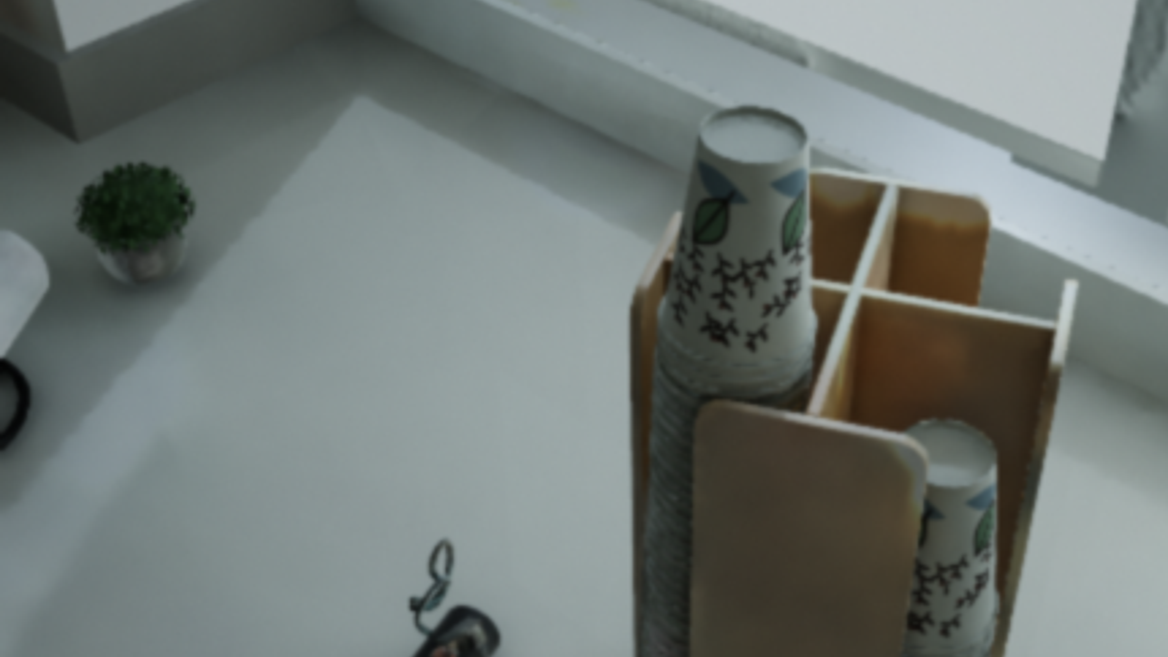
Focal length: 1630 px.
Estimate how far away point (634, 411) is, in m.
0.966
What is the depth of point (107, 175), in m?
1.648
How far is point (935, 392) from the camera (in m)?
0.949
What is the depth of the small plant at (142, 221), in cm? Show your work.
Physical size: about 12.1 cm
Edges: (106, 168), (176, 269)
Size in the image = sqrt((176 - 106)^2 + (269 - 168)^2) = 123 px
Depth = focal length * physical size / size in the image = 1630 * 12.1 / 123 = 160.3 cm
